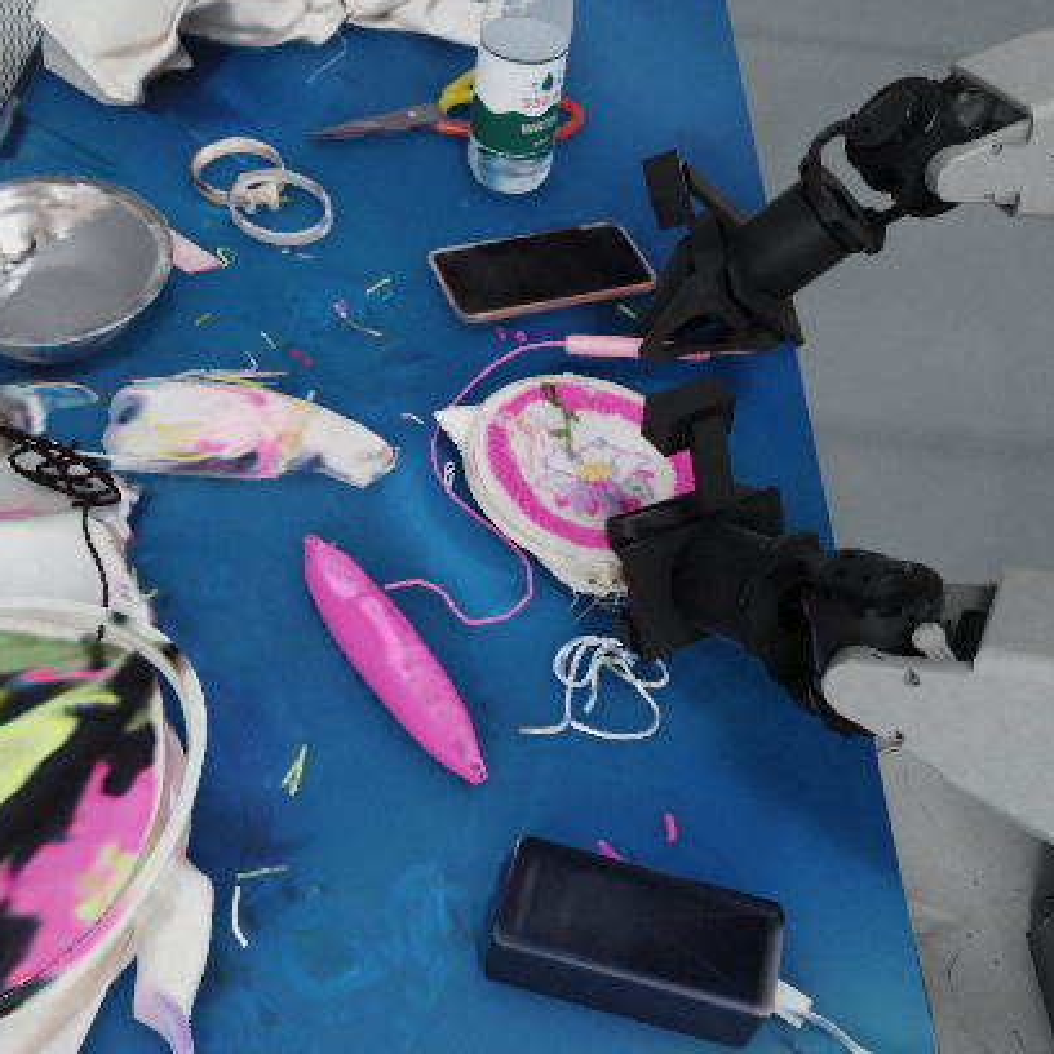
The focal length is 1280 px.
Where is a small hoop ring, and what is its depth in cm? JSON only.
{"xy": [264, 176], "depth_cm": 97.8}
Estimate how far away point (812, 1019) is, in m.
0.595
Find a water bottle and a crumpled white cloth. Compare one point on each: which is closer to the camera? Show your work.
Water bottle: at (523, 1), depth ≈ 91.0 cm
Crumpled white cloth: at (91, 21), depth ≈ 104.4 cm
Depths: 91.0 < 104.4
Closer to the camera: water bottle
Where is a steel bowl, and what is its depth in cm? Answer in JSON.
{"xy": [21, 290], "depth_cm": 87.9}
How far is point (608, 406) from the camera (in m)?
0.853
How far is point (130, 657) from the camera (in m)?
0.641
